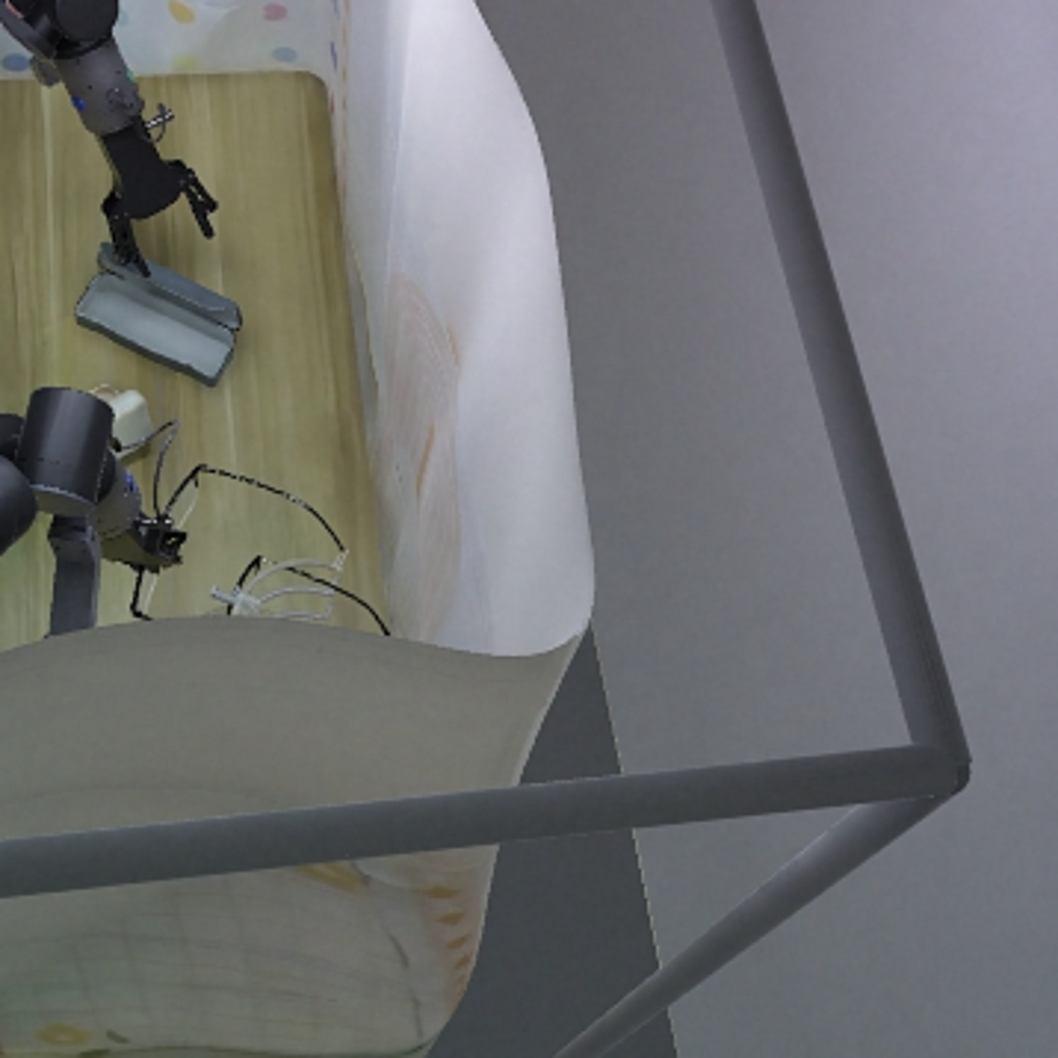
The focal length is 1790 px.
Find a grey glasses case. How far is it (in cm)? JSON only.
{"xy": [187, 329], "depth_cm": 183.2}
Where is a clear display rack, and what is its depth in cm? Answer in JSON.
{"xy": [243, 604], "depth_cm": 152.1}
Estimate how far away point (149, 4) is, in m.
1.909
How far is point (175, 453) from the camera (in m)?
1.771
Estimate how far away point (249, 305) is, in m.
1.856
